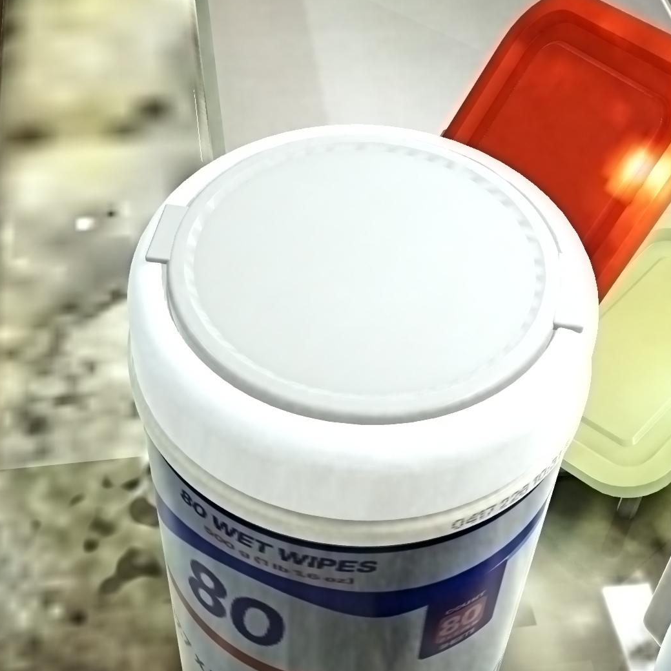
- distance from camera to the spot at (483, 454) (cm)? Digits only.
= 23.9
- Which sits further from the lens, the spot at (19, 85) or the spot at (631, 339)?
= spot at (19, 85)
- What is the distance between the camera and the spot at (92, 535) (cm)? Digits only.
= 45.8
